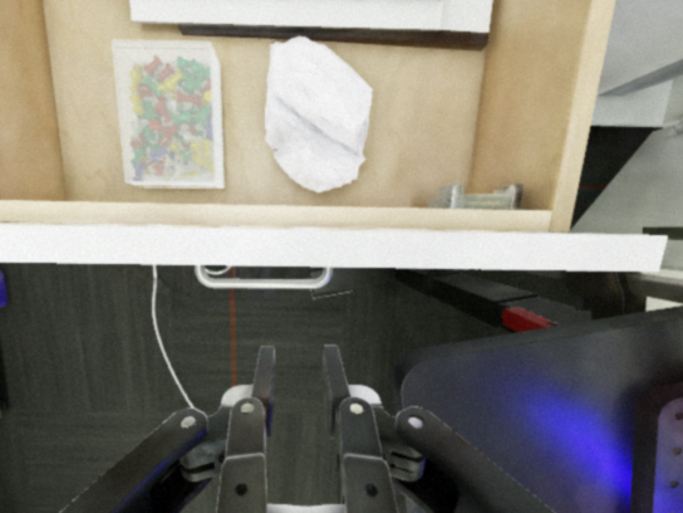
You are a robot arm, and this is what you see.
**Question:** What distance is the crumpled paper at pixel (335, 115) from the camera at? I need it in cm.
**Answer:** Approx. 19.2cm.

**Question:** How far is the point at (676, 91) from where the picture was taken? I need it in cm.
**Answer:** Approx. 98.2cm.

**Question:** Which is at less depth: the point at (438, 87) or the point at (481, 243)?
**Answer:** The point at (481, 243).

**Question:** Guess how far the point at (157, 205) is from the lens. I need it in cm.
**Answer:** Approx. 14.1cm.

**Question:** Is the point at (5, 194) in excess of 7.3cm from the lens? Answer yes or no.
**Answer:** Yes.

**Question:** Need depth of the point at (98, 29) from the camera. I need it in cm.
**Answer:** Approx. 19.5cm.

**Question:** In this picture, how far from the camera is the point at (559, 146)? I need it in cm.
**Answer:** Approx. 18.9cm.

